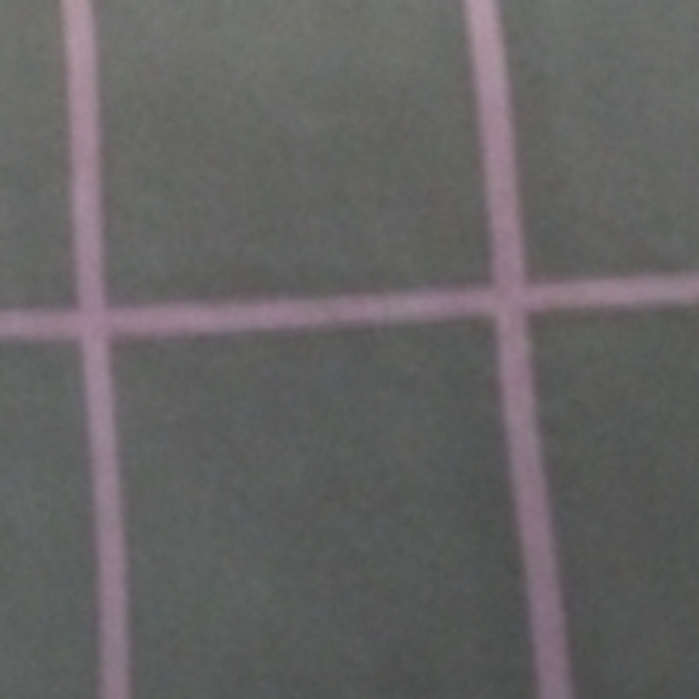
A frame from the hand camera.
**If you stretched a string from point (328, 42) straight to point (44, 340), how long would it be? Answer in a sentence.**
Measured point to point, point (328, 42) and point (44, 340) are 4.1 cm apart.

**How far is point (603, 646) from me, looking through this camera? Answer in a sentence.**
Looking through the camera, point (603, 646) is about 12.4 cm away.

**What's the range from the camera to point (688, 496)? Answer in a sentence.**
Point (688, 496) sits 12.8 cm from the camera.

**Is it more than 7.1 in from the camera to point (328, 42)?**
no

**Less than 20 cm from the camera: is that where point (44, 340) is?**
yes

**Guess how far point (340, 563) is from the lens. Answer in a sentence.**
Seen from the camera, point (340, 563) lies at a depth of 12.3 cm.

